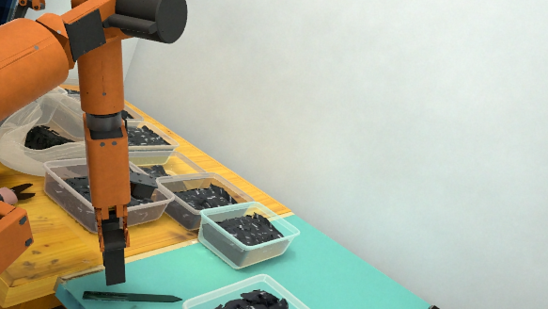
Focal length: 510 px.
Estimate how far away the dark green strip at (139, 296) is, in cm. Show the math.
Real size ~ 12.6 cm
Endpoints: (82, 295), (182, 298)
Apparent size = sqrt((182 - 82)**2 + (298 - 295)**2) = 100 px
Depth = focal length * real size / apparent size = 510 * 12.6 / 100 = 64.3 cm
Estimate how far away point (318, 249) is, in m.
1.037
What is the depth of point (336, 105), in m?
1.147
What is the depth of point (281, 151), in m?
1.211
